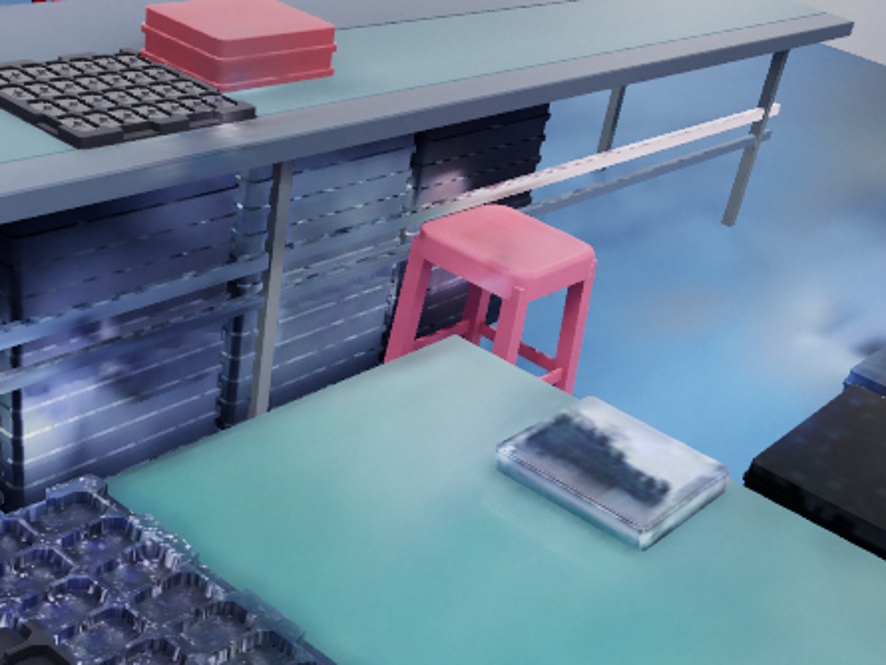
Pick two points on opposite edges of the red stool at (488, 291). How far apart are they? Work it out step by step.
True span ≈ 44.2 cm
Edges: (404, 276), (586, 310)
Span in pixels = sqrt((586 - 404)^2 + (310 - 276)^2) = 185 px
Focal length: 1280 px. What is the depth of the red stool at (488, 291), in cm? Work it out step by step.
Depth = focal length * true span / span in pixels = 1280 * 44.2 / 185 = 305.8 cm
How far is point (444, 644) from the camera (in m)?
1.205
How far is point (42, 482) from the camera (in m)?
2.511
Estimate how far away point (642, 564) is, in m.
1.374
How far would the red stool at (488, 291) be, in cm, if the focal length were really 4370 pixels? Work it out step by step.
Depth = focal length * true span / span in pixels = 4370 * 44.2 / 185 = 1044.1 cm
